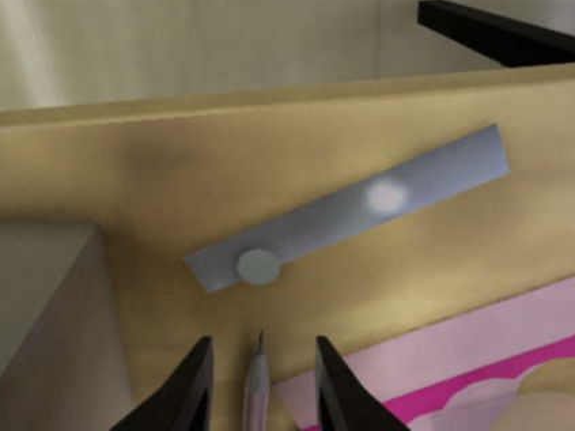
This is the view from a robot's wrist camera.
Input: From end to end, how long is the grey strip?
Output: Around 0.115 m
Input: Of the pale pink card sheet at <423, 367> and the grey strip, which lies nearer to the camera?
Output: The grey strip
